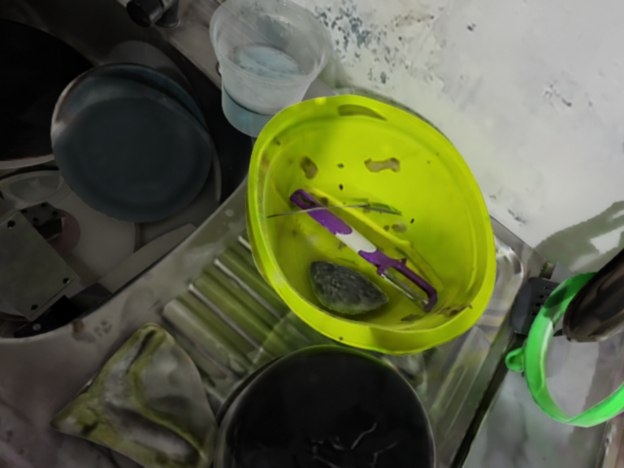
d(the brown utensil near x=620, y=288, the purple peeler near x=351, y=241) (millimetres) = 234
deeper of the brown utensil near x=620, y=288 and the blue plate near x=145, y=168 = blue plate
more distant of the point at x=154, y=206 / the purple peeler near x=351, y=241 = point at x=154, y=206
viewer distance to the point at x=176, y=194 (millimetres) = 587
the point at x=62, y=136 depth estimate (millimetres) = 498
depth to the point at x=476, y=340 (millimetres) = 475
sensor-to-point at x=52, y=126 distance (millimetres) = 491
